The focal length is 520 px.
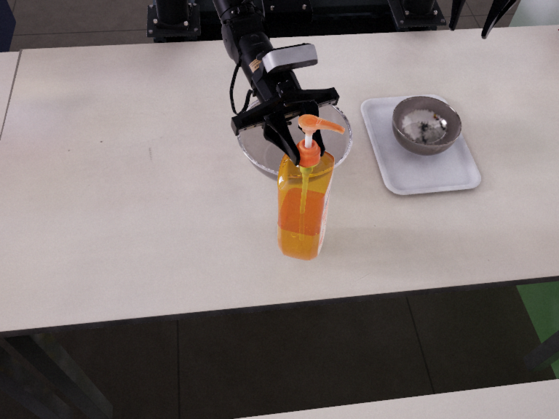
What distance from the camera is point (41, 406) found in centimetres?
126.2

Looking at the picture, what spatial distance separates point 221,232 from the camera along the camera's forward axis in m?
0.944

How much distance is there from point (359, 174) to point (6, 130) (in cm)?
71.9

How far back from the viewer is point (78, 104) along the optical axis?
1110mm

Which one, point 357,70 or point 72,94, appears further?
point 357,70

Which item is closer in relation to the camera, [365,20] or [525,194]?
[525,194]

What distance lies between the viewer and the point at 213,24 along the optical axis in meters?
1.320

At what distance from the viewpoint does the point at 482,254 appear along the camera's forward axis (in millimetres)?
942

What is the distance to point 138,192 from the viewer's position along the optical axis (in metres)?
0.987

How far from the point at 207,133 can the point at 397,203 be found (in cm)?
41.0

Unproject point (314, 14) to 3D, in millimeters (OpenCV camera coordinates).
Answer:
(88, -498, 1336)

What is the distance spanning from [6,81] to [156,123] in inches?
14.34

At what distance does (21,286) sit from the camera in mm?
867

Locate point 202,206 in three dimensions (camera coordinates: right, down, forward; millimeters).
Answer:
(-143, -5, 974)

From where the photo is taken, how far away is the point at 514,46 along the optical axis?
1284 millimetres

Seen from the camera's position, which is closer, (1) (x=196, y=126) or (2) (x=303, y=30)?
(1) (x=196, y=126)

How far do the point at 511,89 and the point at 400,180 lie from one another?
0.400 m
